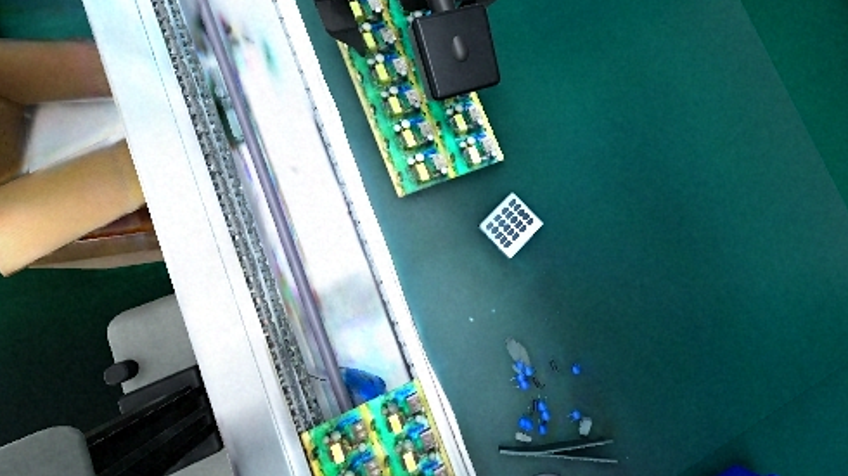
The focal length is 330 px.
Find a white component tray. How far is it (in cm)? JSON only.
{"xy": [499, 224], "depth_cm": 29.1}
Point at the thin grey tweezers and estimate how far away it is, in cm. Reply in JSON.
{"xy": [561, 450], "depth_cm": 27.3}
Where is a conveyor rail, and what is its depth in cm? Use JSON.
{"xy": [215, 324], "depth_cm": 25.9}
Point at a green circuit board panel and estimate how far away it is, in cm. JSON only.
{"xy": [367, 452], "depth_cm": 26.5}
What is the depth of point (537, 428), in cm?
27.7
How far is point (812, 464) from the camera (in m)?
0.315
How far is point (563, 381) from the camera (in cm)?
28.6
